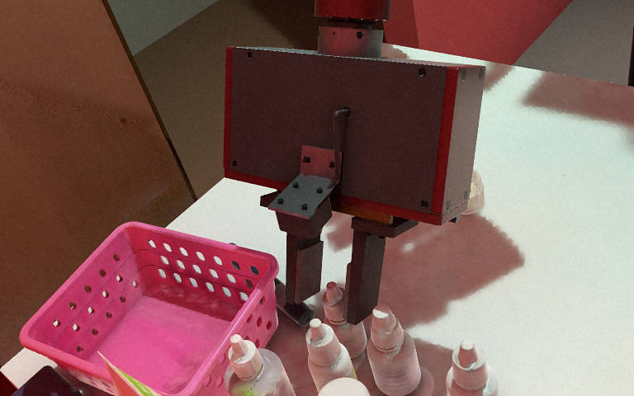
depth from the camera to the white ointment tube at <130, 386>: 30.1 cm
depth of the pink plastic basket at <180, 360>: 46.9 cm
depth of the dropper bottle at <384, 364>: 38.7 cm
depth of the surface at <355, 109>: 35.0 cm
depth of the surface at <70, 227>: 85.6 cm
